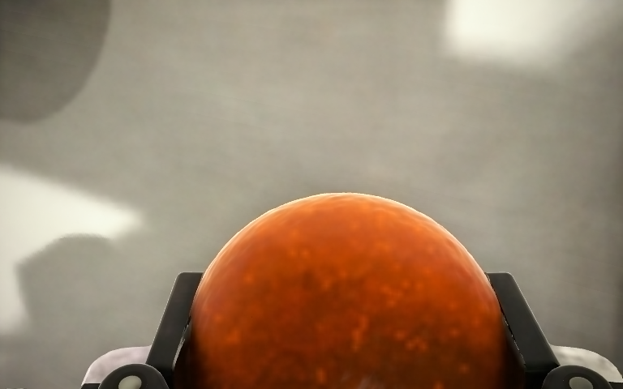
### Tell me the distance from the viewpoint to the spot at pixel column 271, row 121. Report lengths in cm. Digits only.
18.8

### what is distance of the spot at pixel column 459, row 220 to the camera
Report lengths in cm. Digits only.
20.2

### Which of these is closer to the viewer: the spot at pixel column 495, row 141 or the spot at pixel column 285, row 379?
spot at pixel column 285, row 379

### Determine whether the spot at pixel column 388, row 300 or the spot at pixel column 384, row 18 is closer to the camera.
spot at pixel column 388, row 300

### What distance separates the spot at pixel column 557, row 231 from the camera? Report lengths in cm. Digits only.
20.4

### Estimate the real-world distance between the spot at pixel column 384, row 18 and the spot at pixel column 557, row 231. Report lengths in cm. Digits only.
8.5

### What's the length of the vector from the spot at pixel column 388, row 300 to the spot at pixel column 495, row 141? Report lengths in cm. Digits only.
8.6

